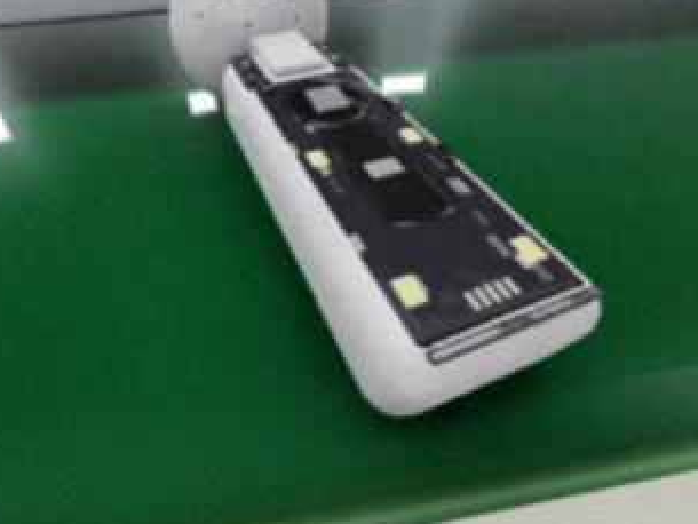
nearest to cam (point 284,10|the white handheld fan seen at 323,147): The white handheld fan seen at 323,147
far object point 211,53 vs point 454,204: Point 211,53
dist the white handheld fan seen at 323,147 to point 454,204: 0.031m
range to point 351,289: 0.068m
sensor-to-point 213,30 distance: 0.102m
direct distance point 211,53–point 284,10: 0.030m
